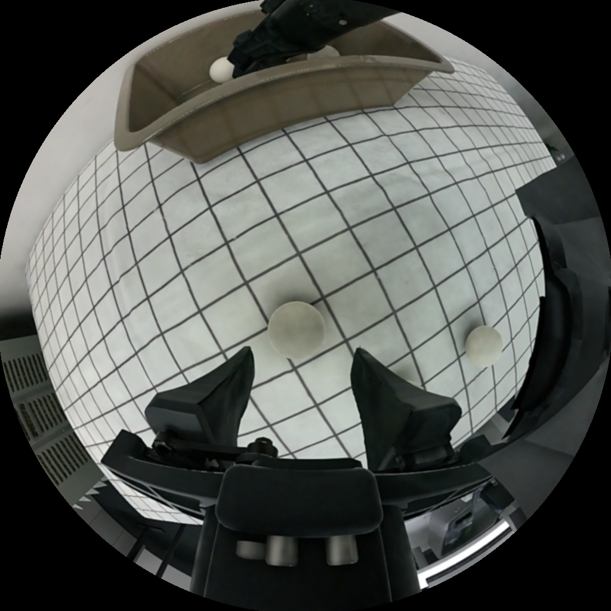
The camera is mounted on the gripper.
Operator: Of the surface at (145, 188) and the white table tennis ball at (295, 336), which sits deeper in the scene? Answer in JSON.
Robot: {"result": "surface at (145, 188)"}
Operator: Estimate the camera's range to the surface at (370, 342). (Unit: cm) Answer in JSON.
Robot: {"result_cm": 16.9}
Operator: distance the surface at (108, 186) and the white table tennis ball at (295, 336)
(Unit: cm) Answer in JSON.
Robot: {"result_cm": 29.9}
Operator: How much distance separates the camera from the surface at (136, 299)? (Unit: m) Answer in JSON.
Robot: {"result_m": 0.164}
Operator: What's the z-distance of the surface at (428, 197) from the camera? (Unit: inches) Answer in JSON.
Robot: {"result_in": 6.5}
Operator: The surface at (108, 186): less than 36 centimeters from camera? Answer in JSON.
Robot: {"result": true}
